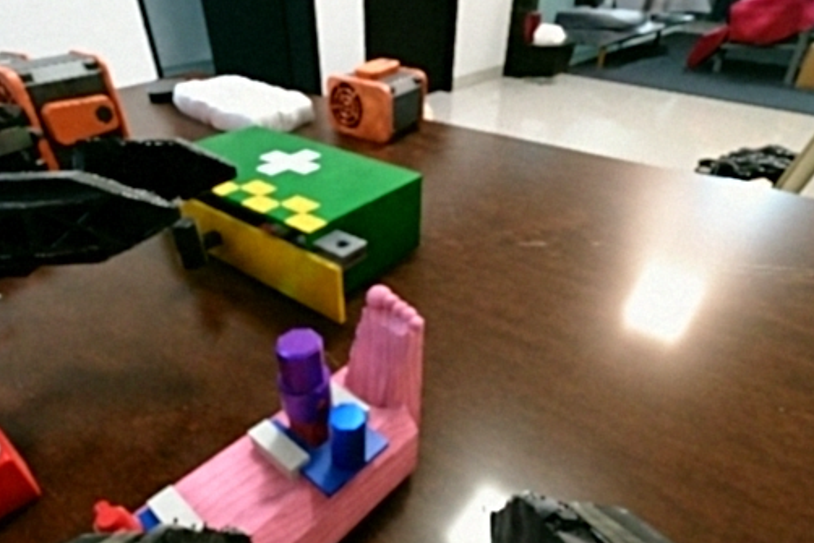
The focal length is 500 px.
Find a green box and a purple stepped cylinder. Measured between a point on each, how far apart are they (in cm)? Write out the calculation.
Green box: pixel (294, 193), depth ≈ 32.0 cm
Purple stepped cylinder: pixel (302, 388), depth ≈ 16.4 cm
Gap in the image plane ≈ 11.3 cm
Depth gap = 32.0 - 16.4 = 15.6 cm
Distance = sqrt(gap in the image plane^2 + depth gap^2) = sqrt(11.3^2 + 15.6^2) = 19.3 cm
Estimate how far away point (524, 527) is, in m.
0.07
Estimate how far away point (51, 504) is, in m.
0.21
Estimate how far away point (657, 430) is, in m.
0.24
